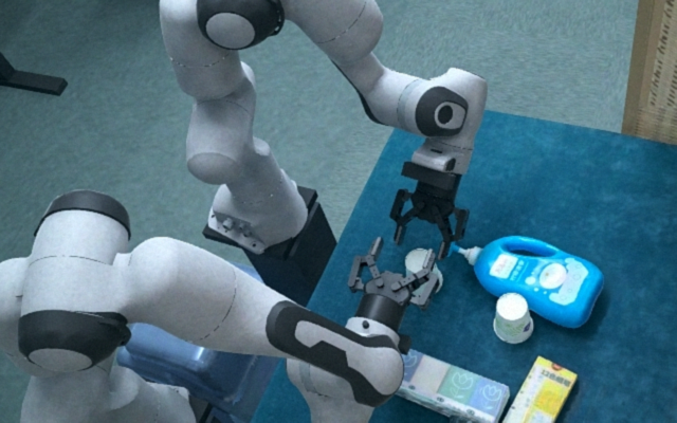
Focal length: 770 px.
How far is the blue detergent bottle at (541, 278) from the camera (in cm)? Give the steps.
True size ≈ 22.1 cm
Opposite edges: (482, 251), (594, 302)
Apparent size = √((594 - 482)² + (302 - 251)²) = 123 px
Depth = focal length · true size / apparent size = 770 · 22.1 / 123 = 138.3 cm
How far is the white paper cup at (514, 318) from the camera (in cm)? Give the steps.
True size ≈ 6.3 cm
Opposite edges: (495, 318), (530, 318)
Apparent size = 530 - 495 = 35 px
Depth = focal length · true size / apparent size = 770 · 6.3 / 35 = 138.6 cm
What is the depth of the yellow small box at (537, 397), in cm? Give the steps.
True size ≈ 7.4 cm
Opposite edges: (520, 388), (560, 409)
Apparent size = √((560 - 520)² + (409 - 388)²) = 45 px
Depth = focal length · true size / apparent size = 770 · 7.4 / 45 = 126.6 cm
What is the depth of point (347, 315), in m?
1.505
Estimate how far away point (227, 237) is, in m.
1.643
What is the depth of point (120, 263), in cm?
87.8
